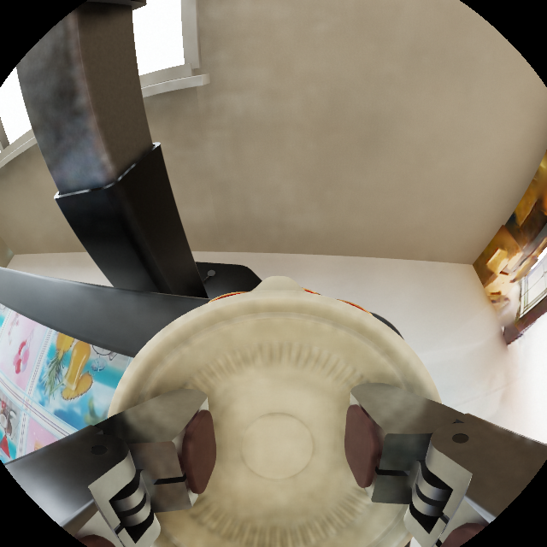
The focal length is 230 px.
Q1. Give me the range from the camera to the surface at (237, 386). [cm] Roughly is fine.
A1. 12 cm

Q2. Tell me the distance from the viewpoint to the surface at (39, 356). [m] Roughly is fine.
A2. 0.15 m

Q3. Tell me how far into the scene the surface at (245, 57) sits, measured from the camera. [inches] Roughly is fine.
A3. 19 in

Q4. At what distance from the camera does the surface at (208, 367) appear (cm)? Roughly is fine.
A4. 11 cm

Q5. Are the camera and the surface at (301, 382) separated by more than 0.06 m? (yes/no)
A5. yes

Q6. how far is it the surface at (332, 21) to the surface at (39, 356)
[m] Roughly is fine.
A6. 1.00 m

